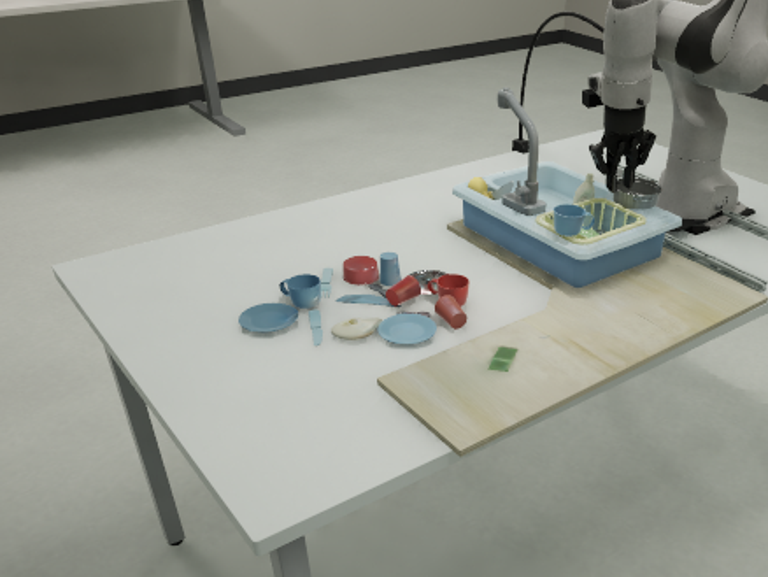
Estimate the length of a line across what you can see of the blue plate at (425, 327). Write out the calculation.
Actual size ≈ 10.0 cm
Opposite edges: (376, 328), (436, 328)
Size in pixels = 436 − 376 = 60 px
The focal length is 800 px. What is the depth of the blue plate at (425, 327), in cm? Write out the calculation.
Distance = focal length × actual size ÷ size in pixels = 800 × 10.0 ÷ 60 = 133.3 cm
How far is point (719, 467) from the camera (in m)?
2.227
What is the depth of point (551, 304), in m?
1.424
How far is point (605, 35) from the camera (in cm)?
134.3
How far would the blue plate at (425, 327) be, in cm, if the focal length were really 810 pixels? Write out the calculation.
Distance = focal length × actual size ÷ size in pixels = 810 × 10.0 ÷ 60 = 135.0 cm
